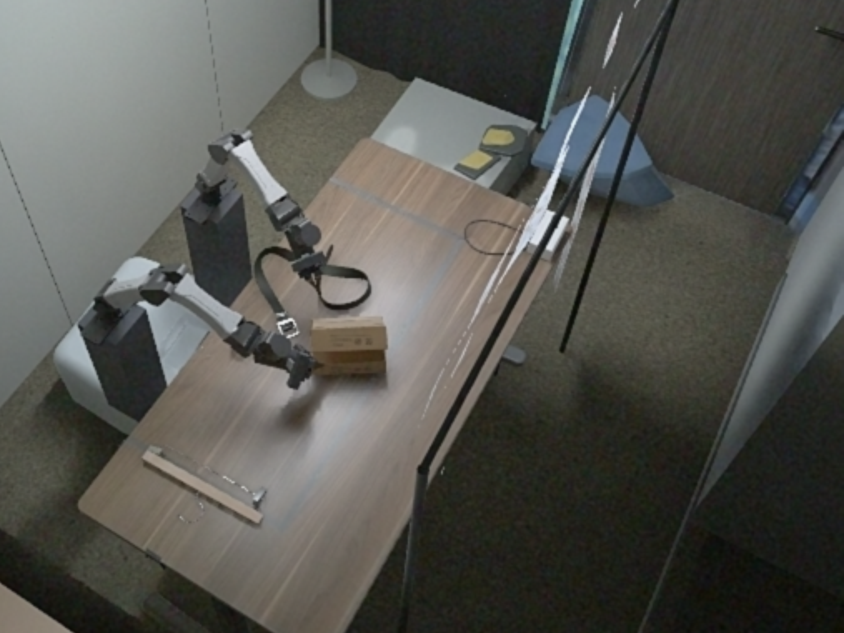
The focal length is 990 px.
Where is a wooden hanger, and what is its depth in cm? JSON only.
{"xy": [198, 485], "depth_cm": 249.1}
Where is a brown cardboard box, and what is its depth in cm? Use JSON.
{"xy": [365, 347], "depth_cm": 258.1}
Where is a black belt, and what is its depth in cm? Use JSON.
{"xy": [258, 275], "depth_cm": 287.6}
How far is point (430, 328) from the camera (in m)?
2.770
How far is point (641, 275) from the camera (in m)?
3.903
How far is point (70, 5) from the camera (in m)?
3.008
